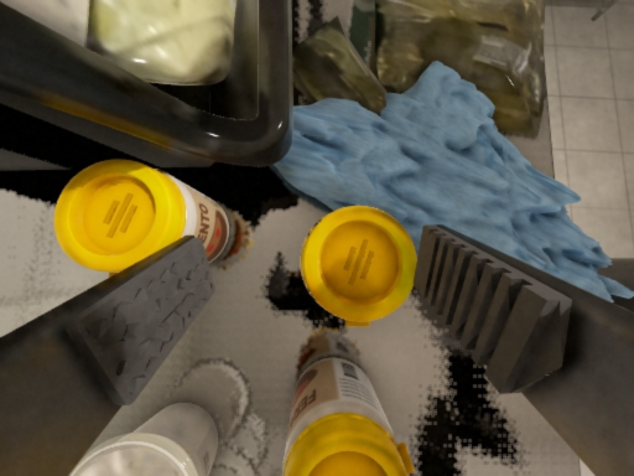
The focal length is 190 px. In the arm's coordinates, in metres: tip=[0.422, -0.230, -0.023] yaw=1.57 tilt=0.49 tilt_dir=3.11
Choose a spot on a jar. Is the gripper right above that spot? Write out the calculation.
Jar: pixel (211, 218)
Spot straight below the gripper: (315, 260)
Offset right in the image ≈ -0.063 m
Offset up in the image ≈ 0.028 m
Image right, in the arm's axes = (cos(yaw), sin(yaw)) = (cos(1.57), sin(1.57)) = (0.001, 1.000)
Image up, in the arm's axes = (-sin(yaw), cos(yaw)) = (-1.000, 0.001)
Move = offset right * image right + offset up * image up = -0.063 * (0.001, 1.000) + 0.028 * (-1.000, 0.001) = (-0.028, -0.063) m
Goal = tip + move = (0.422, -0.230) + (-0.028, -0.063) = (0.394, -0.293) m
Length of the move = sqrt((-0.028)^2 + (-0.063)^2) = 0.069 m
Lined up (within 0.02 m)? 0.069 >= 0.02, so no
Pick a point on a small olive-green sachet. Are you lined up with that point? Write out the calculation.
Small olive-green sachet: pixel (316, 57)
Spot straight below the gripper: (315, 260)
Offset right in the image ≈ 0.008 m
Offset up in the image ≈ 0.161 m
Image right, in the arm's axes = (cos(yaw), sin(yaw)) = (cos(1.57), sin(1.57)) = (0.001, 1.000)
Image up, in the arm's axes = (-sin(yaw), cos(yaw)) = (-1.000, 0.001)
Move = offset right * image right + offset up * image up = 0.008 * (0.001, 1.000) + 0.161 * (-1.000, 0.001) = (-0.161, 0.008) m
Goal = tip + move = (0.422, -0.230) + (-0.161, 0.008) = (0.261, -0.222) m
Length of the move = sqrt((-0.161)^2 + 0.008^2) = 0.161 m
Lined up (within 0.02 m)? 0.161 >= 0.02, so no
